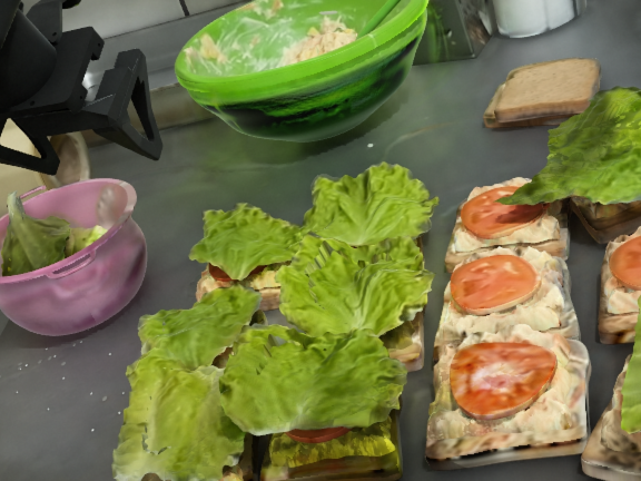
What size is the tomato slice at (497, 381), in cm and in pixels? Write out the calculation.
Actual span ≈ 6.0 cm
Opposite edges: (449, 381), (551, 381)
Span in pixels = 551 - 449 = 102 px
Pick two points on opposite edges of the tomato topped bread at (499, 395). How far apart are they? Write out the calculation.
Actual span ≈ 9.3 cm
Opposite edges: (429, 404), (588, 384)
Span in pixels = √((588 - 429)² + (404 - 384)²) = 160 px
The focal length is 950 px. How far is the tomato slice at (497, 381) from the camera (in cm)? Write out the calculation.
Depth = focal length · actual span / span in pixels = 950 · 6.0 / 102 = 55.9 cm
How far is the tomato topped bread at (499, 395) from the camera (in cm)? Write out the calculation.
Depth = focal length · actual span / span in pixels = 950 · 9.3 / 160 = 55.2 cm
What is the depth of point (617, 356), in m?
0.581
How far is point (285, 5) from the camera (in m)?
1.085
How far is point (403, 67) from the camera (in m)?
0.926
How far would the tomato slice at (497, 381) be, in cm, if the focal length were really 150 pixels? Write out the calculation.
Depth = focal length · actual span / span in pixels = 150 · 6.0 / 102 = 8.8 cm
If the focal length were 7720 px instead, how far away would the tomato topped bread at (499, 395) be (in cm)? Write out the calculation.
Depth = focal length · actual span / span in pixels = 7720 · 9.3 / 160 = 448.7 cm
